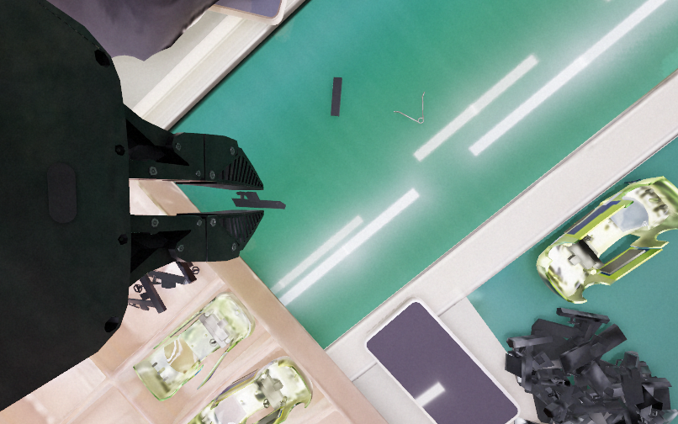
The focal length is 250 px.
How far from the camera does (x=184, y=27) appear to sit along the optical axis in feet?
0.778

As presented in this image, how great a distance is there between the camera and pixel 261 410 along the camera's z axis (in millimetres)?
273

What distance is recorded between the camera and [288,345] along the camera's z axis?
228 millimetres

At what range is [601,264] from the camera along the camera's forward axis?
0.234 meters

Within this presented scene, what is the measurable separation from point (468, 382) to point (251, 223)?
0.264 metres

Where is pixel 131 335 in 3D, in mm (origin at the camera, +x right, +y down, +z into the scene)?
(-231, 137, 275)

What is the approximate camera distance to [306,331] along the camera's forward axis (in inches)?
10.49

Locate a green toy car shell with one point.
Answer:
(614,219)

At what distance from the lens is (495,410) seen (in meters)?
0.250

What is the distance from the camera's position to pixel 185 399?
27.0cm

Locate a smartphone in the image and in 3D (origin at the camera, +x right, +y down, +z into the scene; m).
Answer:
(447, 394), at (0.110, 0.188, 0.253)

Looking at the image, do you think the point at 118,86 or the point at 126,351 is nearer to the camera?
the point at 118,86

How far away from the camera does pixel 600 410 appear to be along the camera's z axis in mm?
232

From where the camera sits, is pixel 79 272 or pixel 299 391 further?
pixel 299 391

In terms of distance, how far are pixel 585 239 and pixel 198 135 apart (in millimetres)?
327

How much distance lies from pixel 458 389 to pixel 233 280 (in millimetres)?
251

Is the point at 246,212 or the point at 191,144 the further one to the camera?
the point at 246,212

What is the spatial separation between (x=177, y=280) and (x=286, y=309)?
12.2 cm

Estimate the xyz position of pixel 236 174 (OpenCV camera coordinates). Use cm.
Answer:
(-6.7, -2.4, 16.2)
